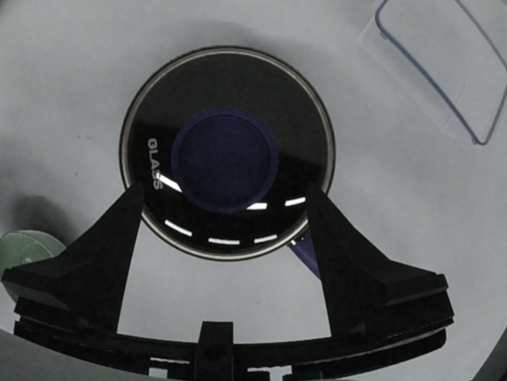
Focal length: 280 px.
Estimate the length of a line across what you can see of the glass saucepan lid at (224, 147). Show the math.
Physical size ≈ 16.6 cm
Opposite edges: (180, 59), (275, 248)
Apparent size = sqrt((275 - 180)^2 + (248 - 59)^2) = 212 px
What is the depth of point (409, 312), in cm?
6.7
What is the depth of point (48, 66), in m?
0.29
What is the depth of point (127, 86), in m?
0.29
